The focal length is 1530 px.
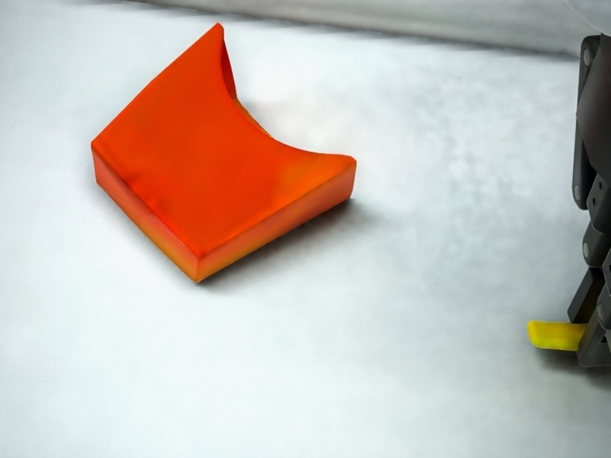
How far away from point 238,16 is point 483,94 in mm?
102

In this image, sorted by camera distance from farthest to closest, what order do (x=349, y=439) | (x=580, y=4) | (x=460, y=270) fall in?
(x=460, y=270) > (x=349, y=439) > (x=580, y=4)

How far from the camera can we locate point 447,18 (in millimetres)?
599

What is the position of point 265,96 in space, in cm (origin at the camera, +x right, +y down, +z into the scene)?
(-1.5, -5.1, 59.0)

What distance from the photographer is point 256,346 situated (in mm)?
535

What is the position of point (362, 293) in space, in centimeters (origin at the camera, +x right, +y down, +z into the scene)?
(2.1, 2.3, 54.9)

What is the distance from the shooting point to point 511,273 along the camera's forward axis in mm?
558

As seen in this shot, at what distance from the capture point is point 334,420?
0.523 meters

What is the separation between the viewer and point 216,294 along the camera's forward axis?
54.5 cm

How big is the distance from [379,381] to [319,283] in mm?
43

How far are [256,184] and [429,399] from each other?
9.6cm

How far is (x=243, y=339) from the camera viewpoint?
1.760 feet

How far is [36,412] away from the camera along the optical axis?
0.517 metres

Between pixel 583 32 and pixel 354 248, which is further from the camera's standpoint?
pixel 583 32

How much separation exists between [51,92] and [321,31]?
109mm

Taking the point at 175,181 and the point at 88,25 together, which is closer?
the point at 175,181

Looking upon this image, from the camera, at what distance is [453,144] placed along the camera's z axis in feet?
1.919
